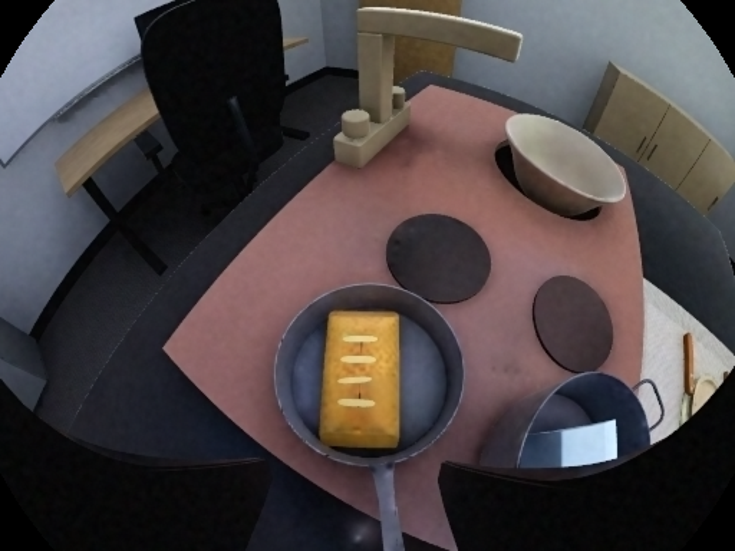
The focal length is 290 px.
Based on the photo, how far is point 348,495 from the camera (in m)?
0.155

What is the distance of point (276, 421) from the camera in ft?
0.599

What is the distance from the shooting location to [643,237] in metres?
0.325

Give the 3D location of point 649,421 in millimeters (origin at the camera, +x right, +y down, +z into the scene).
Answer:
(324, 168, 184)

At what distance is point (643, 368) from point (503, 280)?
0.774 feet

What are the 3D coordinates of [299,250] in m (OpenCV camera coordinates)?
(-0.063, -0.023, 0.261)

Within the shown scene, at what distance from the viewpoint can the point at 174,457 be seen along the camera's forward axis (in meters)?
0.192

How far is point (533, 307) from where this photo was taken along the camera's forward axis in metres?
0.223

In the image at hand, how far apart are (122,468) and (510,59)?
0.313 m

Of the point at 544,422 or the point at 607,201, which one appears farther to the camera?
the point at 607,201

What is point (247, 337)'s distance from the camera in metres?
0.217

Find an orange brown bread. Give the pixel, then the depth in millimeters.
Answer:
[362,379], 163 millimeters

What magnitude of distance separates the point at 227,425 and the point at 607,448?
0.285 meters

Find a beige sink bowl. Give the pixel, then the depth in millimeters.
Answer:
(554, 155), 353 millimeters

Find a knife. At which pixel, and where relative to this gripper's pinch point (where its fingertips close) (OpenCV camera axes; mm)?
(686, 339), offset (459, 20, 131)

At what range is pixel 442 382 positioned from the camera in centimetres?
19.1

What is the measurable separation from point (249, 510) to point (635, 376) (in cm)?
32.1

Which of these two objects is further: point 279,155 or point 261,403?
point 279,155

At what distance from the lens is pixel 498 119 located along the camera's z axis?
0.402 metres
